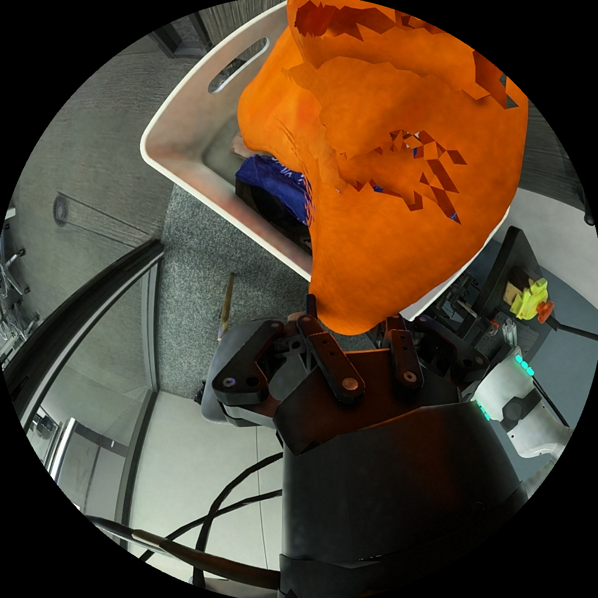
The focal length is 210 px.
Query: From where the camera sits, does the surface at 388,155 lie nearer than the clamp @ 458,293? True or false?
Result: true
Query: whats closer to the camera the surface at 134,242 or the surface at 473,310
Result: When the surface at 134,242 and the surface at 473,310 are compared by distance to the camera, the closer is the surface at 473,310.
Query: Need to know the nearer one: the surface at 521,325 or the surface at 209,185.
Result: Looking at the surface at 521,325 and the surface at 209,185, what sits nearer the lens is the surface at 209,185.
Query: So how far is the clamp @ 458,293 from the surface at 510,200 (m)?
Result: The estimated distance from the surface at 510,200 to the clamp @ 458,293 is 0.344 m.
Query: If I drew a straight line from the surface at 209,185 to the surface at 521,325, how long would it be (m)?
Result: The Euclidean distance from the surface at 209,185 to the surface at 521,325 measures 0.714 m.
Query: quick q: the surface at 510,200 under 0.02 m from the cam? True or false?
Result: false
